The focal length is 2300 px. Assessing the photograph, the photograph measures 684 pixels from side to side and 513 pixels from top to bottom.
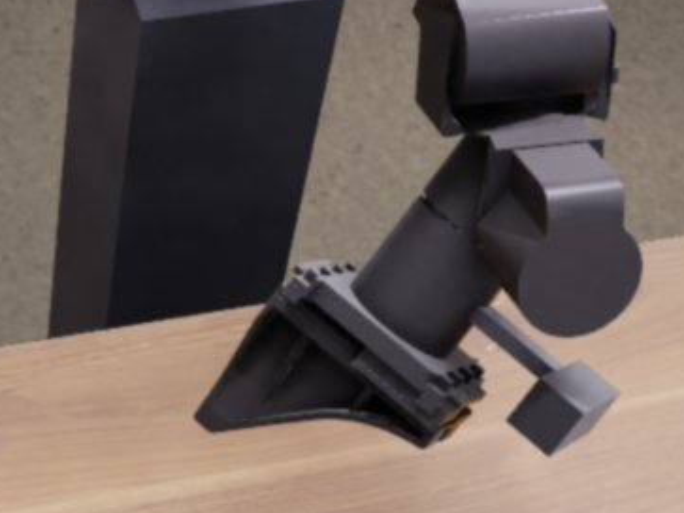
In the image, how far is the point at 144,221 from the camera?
1651 millimetres

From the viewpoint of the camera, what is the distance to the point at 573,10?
3.280 ft

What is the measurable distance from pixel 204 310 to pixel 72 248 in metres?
0.126

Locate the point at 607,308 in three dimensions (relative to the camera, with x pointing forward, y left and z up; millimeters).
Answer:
(990, -114, -22)

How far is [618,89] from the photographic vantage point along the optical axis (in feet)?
8.961

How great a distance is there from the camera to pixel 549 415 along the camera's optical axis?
100.9 centimetres

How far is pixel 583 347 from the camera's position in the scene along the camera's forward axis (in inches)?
53.93

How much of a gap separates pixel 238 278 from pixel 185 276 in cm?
4.5

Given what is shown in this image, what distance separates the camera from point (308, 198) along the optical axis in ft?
8.381

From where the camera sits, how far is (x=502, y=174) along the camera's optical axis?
995 millimetres

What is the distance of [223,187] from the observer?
165.0 centimetres

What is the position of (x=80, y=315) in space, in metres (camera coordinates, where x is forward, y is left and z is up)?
(1.827, 0.208, -0.047)

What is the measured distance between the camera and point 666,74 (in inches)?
108.60

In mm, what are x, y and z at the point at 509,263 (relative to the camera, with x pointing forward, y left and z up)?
(978, -71, -3)

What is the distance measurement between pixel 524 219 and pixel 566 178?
2.7 cm

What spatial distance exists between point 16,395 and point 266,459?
0.477 feet
